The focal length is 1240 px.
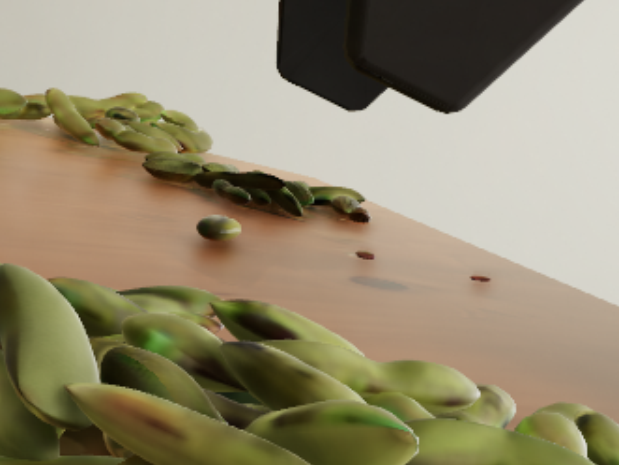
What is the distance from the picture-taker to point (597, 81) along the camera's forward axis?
4.747 ft

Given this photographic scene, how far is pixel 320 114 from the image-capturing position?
130.9cm

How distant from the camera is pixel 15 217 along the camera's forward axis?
33.2cm

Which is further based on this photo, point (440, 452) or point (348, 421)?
point (440, 452)

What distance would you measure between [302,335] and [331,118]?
1137 millimetres

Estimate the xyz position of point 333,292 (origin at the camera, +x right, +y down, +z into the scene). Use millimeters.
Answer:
(6, 15, 308)

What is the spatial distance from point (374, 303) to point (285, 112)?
39.37 inches

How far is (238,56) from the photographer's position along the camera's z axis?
49.54 inches

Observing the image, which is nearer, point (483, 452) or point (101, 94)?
point (483, 452)

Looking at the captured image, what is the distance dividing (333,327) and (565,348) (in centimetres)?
6.0

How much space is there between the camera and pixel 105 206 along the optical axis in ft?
1.24

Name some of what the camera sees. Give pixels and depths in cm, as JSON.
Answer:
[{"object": "green pods", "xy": [139, 135], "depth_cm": 49.6}, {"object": "dark green pod", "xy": [262, 182], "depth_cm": 43.1}]

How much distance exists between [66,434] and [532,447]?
0.213 feet

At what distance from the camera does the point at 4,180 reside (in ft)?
1.28

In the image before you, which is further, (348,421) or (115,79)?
(115,79)

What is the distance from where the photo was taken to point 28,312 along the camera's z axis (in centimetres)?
15.3

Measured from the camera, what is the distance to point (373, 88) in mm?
188

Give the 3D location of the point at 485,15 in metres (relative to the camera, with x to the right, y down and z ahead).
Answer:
(0.019, -0.024, 0.134)
